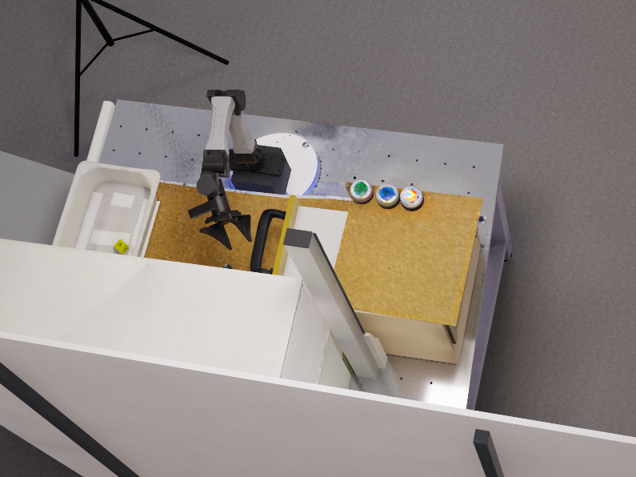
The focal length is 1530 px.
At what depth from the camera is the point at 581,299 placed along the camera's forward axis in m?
5.729

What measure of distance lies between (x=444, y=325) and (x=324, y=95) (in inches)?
77.21

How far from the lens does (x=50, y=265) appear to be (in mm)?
4367

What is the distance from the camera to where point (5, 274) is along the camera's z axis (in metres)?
4.388

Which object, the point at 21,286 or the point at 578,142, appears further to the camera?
the point at 578,142

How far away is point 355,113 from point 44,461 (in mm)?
1842

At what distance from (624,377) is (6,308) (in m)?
2.371

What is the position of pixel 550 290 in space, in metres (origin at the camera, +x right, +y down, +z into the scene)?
(0.874, 0.197, 5.765)

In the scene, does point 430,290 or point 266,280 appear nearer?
point 266,280

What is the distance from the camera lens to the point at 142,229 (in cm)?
494.6

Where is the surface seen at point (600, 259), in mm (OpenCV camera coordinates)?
(1066, 80, 5775)

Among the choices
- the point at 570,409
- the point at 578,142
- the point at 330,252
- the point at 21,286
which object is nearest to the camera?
the point at 21,286

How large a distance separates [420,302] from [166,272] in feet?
2.526

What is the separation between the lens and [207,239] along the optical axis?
16.410ft

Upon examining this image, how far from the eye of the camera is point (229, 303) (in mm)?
4206

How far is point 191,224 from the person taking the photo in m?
5.034

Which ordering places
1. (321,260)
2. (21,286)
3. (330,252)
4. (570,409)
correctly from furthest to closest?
(570,409), (330,252), (21,286), (321,260)

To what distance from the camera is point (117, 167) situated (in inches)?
198.91

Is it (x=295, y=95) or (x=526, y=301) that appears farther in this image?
(x=295, y=95)

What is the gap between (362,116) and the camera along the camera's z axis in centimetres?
620.5

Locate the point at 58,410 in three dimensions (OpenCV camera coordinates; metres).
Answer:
(-0.763, 0.508, 4.533)

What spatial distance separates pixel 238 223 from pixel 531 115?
6.291ft

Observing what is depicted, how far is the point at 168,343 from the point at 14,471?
195.3 cm
